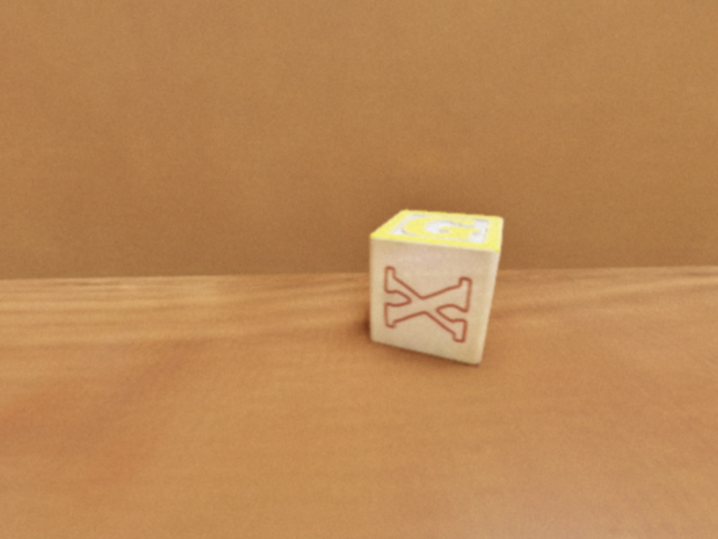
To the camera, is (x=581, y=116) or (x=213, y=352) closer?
(x=213, y=352)

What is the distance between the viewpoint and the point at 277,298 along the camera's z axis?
0.11 m

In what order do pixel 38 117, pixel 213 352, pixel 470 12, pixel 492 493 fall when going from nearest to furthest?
1. pixel 492 493
2. pixel 213 352
3. pixel 470 12
4. pixel 38 117

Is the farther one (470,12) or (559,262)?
(559,262)

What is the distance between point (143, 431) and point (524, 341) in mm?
92

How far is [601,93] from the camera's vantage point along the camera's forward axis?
118 millimetres

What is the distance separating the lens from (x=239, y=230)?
149 millimetres

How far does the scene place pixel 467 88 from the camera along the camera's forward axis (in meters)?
0.12

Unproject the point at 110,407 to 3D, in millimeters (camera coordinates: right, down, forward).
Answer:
(-54, 30, 68)

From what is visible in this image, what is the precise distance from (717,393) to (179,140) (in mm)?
183

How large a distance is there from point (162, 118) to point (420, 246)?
0.12m

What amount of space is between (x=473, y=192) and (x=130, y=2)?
141 mm

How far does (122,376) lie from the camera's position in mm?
77

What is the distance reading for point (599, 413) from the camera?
0.211 ft

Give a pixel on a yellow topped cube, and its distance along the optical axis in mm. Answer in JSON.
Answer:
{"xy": [458, 269], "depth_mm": 71}

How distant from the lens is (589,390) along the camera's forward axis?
0.230 feet

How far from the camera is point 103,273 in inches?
6.48

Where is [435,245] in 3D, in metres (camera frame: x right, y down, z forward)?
(0.017, -0.005, 0.071)
